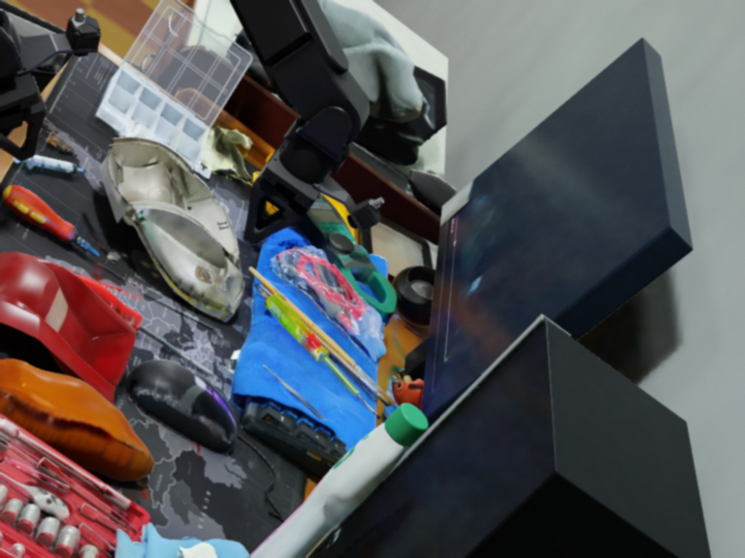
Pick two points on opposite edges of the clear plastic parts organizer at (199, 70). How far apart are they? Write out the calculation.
True size ≈ 13.2 cm
Edge pixels: (126, 55), (223, 106)
Size in the image = √((223 - 126)² + (106 - 55)²) = 110 px
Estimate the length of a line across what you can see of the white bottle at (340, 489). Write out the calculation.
True size ≈ 3.8 cm
Edge pixels: (325, 474), (357, 506)
Size in the image = √((357 - 325)² + (506 - 474)²) = 45 px
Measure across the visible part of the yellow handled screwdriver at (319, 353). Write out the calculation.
True size ≈ 17.7 cm
Edge pixels: (269, 297), (379, 419)
Size in the image = √((379 - 269)² + (419 - 297)²) = 164 px
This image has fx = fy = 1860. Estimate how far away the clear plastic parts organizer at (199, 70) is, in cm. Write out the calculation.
Distance from the camera = focal length × true size / size in the image = 1860 × 13.2 / 110 = 223.2 cm
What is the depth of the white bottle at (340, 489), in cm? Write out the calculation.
Distance from the camera = focal length × true size / size in the image = 1860 × 3.8 / 45 = 157.1 cm
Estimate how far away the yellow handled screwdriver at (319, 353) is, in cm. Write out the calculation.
Distance from the camera = focal length × true size / size in the image = 1860 × 17.7 / 164 = 200.7 cm
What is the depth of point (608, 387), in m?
1.585
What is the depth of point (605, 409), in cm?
154.8
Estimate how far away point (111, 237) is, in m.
1.923
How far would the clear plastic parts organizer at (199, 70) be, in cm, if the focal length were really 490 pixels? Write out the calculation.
Distance from the camera = focal length × true size / size in the image = 490 × 13.2 / 110 = 58.8 cm
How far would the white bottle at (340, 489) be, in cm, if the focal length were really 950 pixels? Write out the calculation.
Distance from the camera = focal length × true size / size in the image = 950 × 3.8 / 45 = 80.2 cm
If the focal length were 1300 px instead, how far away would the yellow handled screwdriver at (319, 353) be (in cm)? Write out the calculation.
Distance from the camera = focal length × true size / size in the image = 1300 × 17.7 / 164 = 140.3 cm
